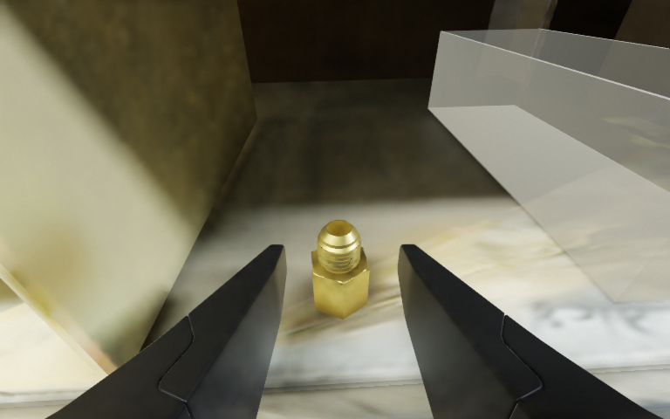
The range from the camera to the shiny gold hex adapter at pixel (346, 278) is 4 in.
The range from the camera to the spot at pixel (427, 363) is 3 in.
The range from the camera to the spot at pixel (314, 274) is 4 in.
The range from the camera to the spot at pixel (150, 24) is 4 in.
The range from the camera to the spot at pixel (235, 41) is 8 in.
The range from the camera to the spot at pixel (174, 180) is 5 in.
